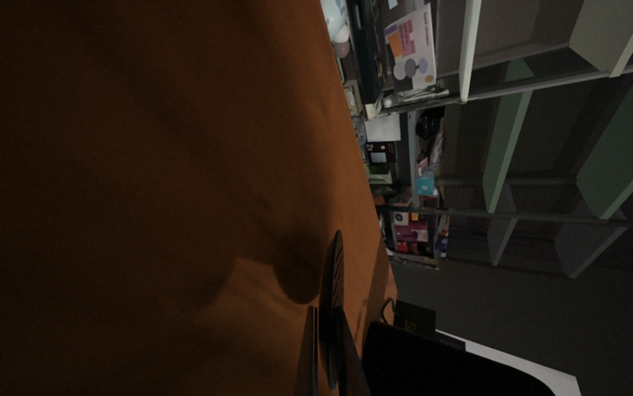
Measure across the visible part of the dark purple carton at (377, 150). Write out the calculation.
Real size ≈ 24.7 cm
Edges: (366, 150), (398, 150)
Size in pixels = 398 - 366 = 32 px
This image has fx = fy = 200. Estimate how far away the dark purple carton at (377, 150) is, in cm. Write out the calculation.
Depth = focal length × real size / size in pixels = 200 × 24.7 / 32 = 154.4 cm
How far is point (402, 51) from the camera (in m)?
0.91
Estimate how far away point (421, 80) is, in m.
0.96
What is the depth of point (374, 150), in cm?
149.9
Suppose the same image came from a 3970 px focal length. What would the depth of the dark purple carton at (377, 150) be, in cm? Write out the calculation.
Depth = focal length × real size / size in pixels = 3970 × 24.7 / 32 = 3064.3 cm
